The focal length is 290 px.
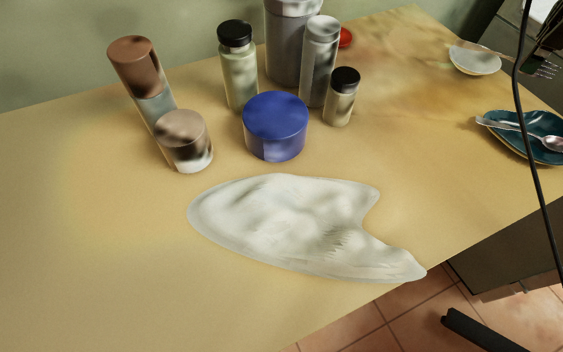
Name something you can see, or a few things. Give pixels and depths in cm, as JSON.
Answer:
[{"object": "crumpled white sheet", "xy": [329, 247], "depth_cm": 35.2}, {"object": "tall grey jar", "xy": [327, 40], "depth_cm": 40.9}, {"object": "short brown tub", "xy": [178, 149], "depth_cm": 38.8}, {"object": "blue tub", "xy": [270, 138], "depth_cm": 40.4}, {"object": "green bottle", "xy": [236, 55], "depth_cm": 41.6}, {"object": "fork", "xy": [457, 43], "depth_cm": 49.2}]

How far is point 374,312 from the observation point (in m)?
1.175

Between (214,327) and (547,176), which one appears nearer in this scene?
(214,327)

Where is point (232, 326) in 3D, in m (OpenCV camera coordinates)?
(-0.056, 0.174, 0.333)

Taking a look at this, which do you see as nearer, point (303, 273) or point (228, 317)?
point (228, 317)

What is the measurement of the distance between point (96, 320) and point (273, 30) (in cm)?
46.4

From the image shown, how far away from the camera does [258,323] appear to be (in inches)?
13.21

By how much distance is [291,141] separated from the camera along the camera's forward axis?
1.368ft

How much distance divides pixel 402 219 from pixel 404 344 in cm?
97.0

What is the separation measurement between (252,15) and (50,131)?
41.0 cm

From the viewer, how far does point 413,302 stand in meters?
1.196

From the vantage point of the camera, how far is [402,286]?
1.228m

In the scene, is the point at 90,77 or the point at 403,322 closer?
the point at 90,77

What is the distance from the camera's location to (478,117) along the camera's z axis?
475mm

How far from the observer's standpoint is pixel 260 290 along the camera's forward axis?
35.5 centimetres

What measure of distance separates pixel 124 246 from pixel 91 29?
1.144 ft

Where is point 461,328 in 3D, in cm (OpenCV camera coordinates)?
(66.0, 55.9, 106.1)

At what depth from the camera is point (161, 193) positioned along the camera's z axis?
0.423 meters
